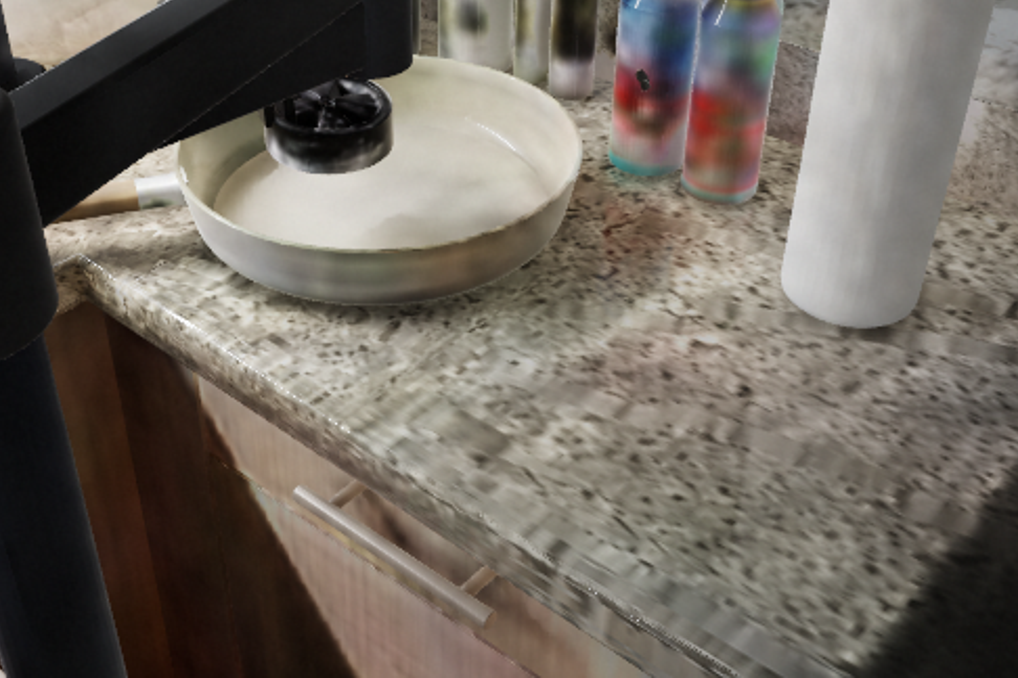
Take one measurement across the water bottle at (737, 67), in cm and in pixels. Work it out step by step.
Real size ≈ 5.4 cm
Opposite edges: (695, 62), (774, 72)
Size in the image = √((774 − 695)² + (72 − 62)²) = 80 px
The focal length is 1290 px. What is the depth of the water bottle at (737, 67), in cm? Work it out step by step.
Distance = focal length × real size / size in the image = 1290 × 5.4 / 80 = 87.1 cm
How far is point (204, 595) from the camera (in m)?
1.085
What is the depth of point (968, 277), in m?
0.867
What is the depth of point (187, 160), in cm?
91.7
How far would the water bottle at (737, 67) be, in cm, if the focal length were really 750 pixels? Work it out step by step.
Distance = focal length × real size / size in the image = 750 × 5.4 / 80 = 50.6 cm
